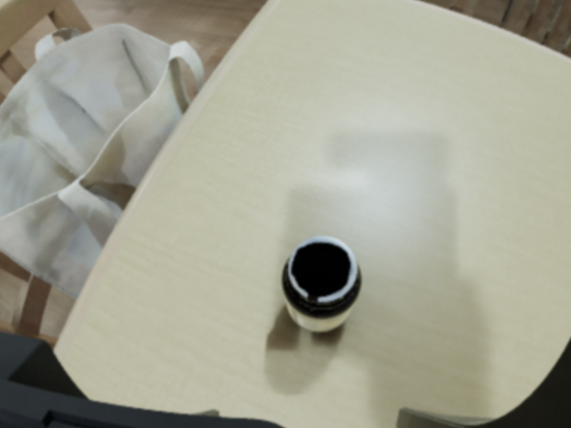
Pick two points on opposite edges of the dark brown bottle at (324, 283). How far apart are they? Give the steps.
True span ≈ 4.5 cm
Edge pixels: (281, 283), (361, 283)
Span in the image = 361 - 281 = 80 px
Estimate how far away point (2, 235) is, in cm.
29.1
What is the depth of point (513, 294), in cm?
27.0
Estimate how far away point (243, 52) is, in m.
0.393
